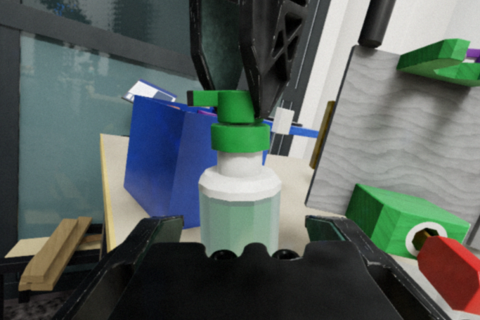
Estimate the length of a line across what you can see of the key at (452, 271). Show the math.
True span ≈ 2.2 cm
Endpoints: (436, 291), (469, 251)
Span in the image = √((469 - 436)² + (291 - 251)²) = 52 px
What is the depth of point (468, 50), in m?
0.220
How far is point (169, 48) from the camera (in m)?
1.022
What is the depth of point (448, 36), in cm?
136.2
